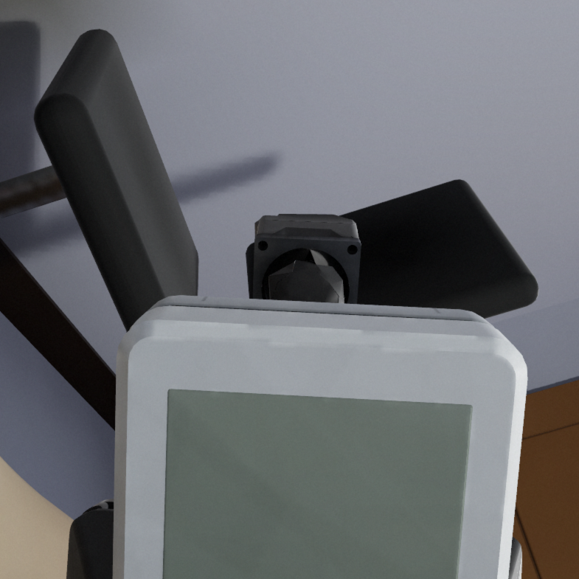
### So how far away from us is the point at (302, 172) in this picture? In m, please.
1.95 metres

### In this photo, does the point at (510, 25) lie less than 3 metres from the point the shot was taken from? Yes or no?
yes

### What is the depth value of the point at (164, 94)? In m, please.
1.70 metres

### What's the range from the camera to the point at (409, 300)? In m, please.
1.24 metres

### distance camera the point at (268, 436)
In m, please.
0.11 metres

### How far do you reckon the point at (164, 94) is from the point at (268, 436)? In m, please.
1.64 metres

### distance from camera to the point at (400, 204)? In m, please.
1.52 metres

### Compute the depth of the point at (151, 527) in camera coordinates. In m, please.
0.11 metres

